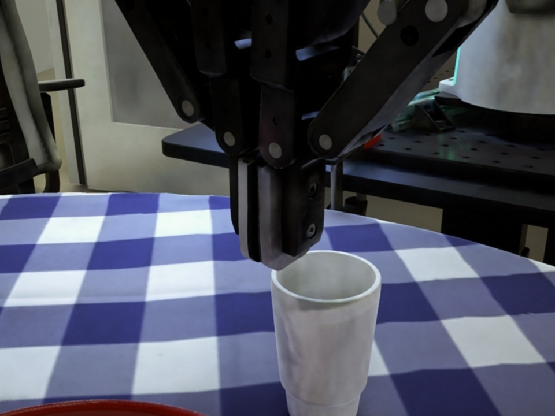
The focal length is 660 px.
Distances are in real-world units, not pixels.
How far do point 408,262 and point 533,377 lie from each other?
125mm

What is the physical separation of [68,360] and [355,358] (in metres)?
0.153

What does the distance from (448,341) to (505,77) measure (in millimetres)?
333

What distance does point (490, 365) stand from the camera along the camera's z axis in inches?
12.93

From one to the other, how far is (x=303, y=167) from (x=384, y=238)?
0.272 metres

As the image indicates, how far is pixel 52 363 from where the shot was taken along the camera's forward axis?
0.330 metres

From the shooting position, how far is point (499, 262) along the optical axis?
0.429 metres

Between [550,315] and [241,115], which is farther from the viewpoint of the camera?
[550,315]

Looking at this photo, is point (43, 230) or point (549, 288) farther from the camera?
point (43, 230)

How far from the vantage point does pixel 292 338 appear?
262mm

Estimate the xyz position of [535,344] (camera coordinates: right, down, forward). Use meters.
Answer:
(0.133, 0.070, 0.345)

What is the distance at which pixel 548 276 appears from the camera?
0.411 meters

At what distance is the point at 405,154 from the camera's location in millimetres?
578

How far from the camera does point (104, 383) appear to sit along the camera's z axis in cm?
31.6

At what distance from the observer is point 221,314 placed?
37.3 cm

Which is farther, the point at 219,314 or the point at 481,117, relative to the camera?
the point at 481,117

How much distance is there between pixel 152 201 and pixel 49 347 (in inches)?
7.88

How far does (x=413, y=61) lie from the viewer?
158mm

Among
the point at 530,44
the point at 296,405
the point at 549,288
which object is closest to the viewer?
the point at 296,405

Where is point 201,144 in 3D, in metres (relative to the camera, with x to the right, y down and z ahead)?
(-0.075, -0.063, 0.656)

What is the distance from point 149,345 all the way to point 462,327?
16.7 centimetres

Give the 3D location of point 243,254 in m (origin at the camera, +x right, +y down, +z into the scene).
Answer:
(-0.011, 0.016, 0.223)

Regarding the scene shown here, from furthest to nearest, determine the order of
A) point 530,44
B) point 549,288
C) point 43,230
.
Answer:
point 530,44, point 43,230, point 549,288
